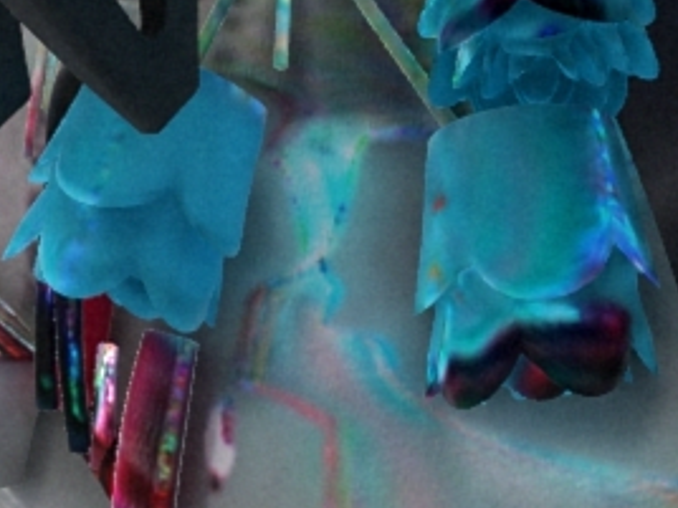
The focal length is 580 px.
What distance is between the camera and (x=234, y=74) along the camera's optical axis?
17.0 cm

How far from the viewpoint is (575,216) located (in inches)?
3.69

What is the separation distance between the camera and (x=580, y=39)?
108 mm

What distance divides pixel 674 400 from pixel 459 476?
5.3cm

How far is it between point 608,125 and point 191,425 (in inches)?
5.05

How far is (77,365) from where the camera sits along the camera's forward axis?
0.501 ft

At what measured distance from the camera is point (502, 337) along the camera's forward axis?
0.10 m

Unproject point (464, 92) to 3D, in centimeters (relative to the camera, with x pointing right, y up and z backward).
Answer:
(3.0, 3.9, -13.5)

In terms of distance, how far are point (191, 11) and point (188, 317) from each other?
0.206ft

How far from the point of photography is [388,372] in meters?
0.14

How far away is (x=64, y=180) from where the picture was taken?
0.356 feet

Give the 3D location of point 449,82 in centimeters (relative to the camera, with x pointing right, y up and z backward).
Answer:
(2.6, 4.0, -13.1)

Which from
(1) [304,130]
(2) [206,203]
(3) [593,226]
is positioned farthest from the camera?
(1) [304,130]

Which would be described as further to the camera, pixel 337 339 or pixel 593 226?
pixel 337 339

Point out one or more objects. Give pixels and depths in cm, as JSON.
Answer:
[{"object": "long thin stick", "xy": [284, 13], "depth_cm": 15.4}, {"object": "paper rose", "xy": [155, 241], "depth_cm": 11.5}]

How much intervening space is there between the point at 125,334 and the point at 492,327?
113 mm

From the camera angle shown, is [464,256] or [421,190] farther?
[421,190]

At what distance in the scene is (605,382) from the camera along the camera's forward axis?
3.54 inches
